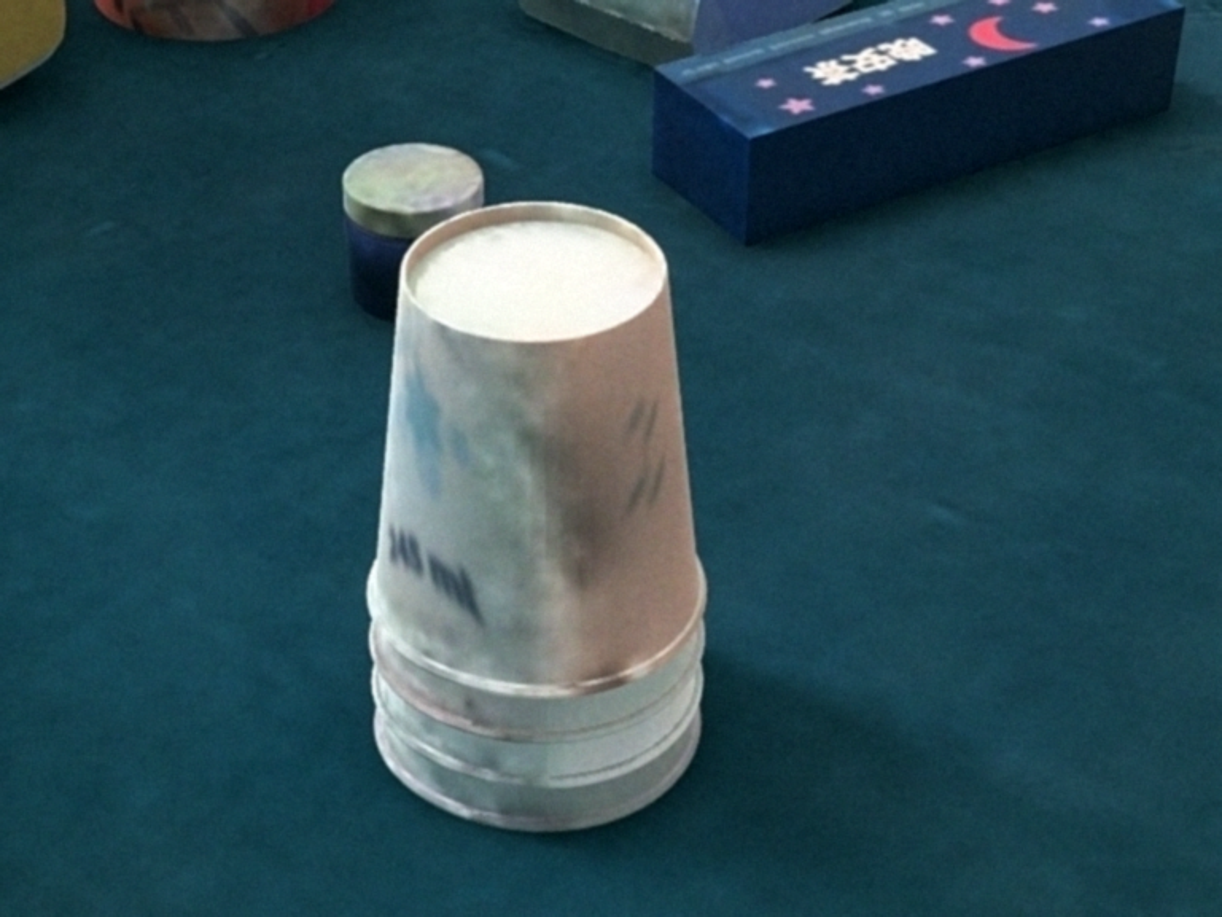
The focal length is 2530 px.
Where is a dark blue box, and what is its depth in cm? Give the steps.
Pixel: (988, 83)
Edges: (651, 171), (1183, 24)
Size in pixels = sqrt((1183 - 651)**2 + (171 - 24)**2) = 552 px
Real size ~ 17.7 cm
Depth = focal length * real size / size in pixels = 2530 * 17.7 / 552 = 81.1 cm
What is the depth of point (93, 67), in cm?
83.0
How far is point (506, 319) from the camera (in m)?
0.50
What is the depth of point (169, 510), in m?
0.64
